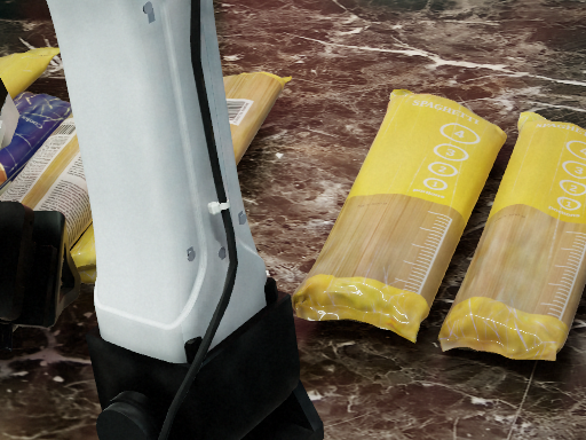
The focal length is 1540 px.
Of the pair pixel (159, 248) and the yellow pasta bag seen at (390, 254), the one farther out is the yellow pasta bag seen at (390, 254).
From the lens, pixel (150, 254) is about 62.3 cm away.
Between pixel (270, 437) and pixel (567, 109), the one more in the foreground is pixel (270, 437).
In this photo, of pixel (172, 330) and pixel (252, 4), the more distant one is pixel (252, 4).
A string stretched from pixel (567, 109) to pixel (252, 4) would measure 33.3 cm.
